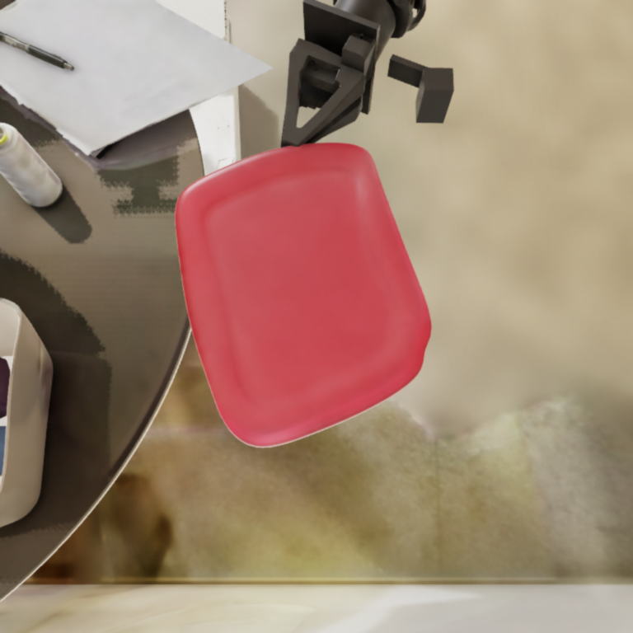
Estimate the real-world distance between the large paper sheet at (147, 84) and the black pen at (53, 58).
About 12.1 centimetres.
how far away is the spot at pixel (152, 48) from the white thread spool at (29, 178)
About 23.3 centimetres.
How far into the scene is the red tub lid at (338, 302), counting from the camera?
About 39.7 centimetres.
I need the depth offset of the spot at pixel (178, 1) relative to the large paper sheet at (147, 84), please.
About 54.6 centimetres.
